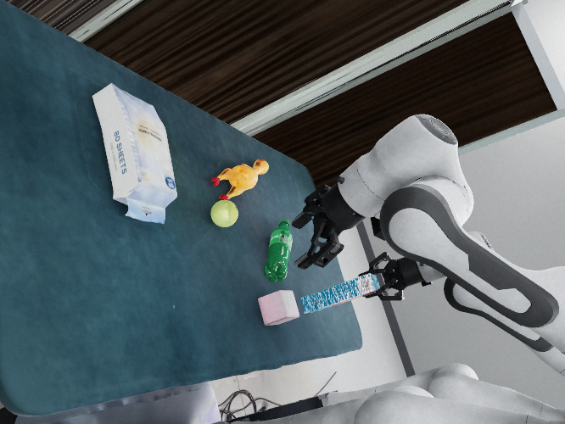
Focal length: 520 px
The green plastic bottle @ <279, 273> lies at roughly 139 cm from the camera.
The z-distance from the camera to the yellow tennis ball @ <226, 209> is 125 cm.
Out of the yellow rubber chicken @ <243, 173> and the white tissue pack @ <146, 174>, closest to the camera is the white tissue pack.
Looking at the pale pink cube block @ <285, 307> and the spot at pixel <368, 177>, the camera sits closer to the spot at pixel <368, 177>.
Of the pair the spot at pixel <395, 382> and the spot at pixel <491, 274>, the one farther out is the spot at pixel <395, 382>.
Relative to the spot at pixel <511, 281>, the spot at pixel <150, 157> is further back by 34 cm.
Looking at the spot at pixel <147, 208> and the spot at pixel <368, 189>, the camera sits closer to the spot at pixel <368, 189>.
